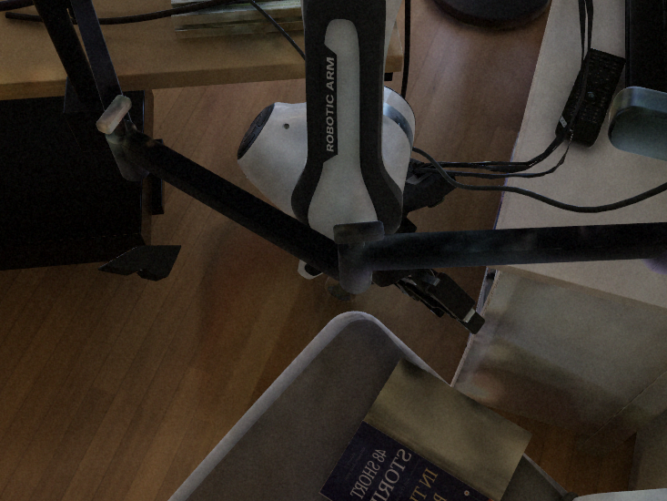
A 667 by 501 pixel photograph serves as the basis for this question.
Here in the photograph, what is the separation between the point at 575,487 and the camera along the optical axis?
1.378 m

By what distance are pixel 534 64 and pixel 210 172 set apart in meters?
1.527

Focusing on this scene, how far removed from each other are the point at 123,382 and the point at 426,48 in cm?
113.7

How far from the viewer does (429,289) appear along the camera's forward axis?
2.587 ft

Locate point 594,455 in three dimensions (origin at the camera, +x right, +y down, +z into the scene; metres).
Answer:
(0.504, 0.396, 1.407)

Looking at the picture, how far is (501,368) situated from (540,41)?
3.569 ft

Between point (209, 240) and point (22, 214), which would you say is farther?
point (209, 240)

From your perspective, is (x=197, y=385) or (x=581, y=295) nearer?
(x=581, y=295)

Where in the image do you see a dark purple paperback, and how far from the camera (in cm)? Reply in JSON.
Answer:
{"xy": [406, 446], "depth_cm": 89.4}

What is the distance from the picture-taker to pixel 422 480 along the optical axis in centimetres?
87.9

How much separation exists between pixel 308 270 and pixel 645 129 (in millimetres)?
459

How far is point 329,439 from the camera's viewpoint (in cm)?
93.0

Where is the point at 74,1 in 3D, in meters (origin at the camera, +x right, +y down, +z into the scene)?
(-0.252, -0.242, 0.706)

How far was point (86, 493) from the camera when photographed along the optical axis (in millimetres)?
1371

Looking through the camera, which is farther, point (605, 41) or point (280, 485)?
point (605, 41)

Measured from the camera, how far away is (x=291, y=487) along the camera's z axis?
0.900 meters

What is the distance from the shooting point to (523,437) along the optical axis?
2.983 feet

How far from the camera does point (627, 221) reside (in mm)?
924
